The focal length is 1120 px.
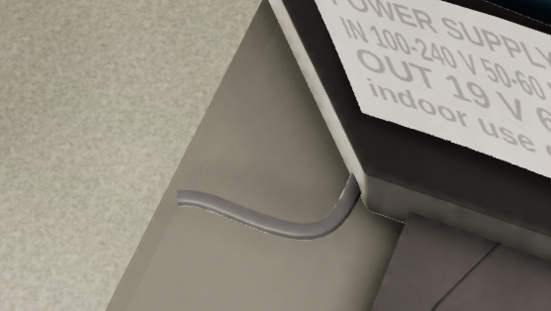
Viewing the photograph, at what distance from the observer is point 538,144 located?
40.5 cm

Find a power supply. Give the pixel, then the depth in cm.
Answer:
[428,85], 42.3 cm

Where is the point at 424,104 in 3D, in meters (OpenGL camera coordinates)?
(0.056, 0.019, -0.419)

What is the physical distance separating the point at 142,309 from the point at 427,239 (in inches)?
4.43

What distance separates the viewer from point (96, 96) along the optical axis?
1398mm

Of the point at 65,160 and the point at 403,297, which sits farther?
the point at 65,160

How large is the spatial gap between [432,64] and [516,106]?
3.6 centimetres

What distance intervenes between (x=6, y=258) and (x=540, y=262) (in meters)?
0.983

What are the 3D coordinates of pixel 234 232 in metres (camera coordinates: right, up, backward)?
(-0.016, -0.030, -0.445)

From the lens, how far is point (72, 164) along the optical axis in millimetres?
1354

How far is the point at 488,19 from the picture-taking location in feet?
1.424

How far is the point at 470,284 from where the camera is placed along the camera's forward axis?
41.1 cm

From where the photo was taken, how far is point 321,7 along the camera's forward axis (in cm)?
44.9

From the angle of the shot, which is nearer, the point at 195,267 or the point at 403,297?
the point at 403,297

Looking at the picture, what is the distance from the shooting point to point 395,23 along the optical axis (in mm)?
440

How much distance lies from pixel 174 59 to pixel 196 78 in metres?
0.041

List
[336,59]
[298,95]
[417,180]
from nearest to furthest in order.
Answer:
[417,180] < [336,59] < [298,95]

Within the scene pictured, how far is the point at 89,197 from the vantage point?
133.2 cm
